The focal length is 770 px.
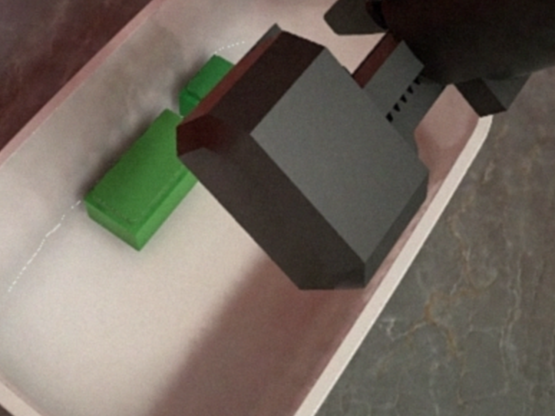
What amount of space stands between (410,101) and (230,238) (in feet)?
0.55

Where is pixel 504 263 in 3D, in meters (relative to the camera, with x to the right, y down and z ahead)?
(0.107, 0.026, 0.382)

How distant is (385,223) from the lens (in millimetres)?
198

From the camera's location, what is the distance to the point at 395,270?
302 millimetres

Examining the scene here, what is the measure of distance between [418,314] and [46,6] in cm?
26.7

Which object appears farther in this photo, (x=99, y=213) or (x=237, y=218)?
(x=99, y=213)

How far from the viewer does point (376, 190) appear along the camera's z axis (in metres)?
0.20

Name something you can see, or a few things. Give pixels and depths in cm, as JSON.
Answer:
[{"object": "green long toy brick", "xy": [158, 184], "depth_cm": 35.7}]

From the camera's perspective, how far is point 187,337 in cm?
35.0

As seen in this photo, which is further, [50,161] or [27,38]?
[27,38]

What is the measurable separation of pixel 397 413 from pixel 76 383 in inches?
5.48

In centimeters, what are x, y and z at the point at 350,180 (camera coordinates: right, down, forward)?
(1.8, -0.7, 19.4)

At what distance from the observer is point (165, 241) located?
1.215 ft

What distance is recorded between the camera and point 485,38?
198 mm

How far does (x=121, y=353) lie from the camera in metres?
0.34

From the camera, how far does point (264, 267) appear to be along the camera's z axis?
0.37 meters

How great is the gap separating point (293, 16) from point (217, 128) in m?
0.24
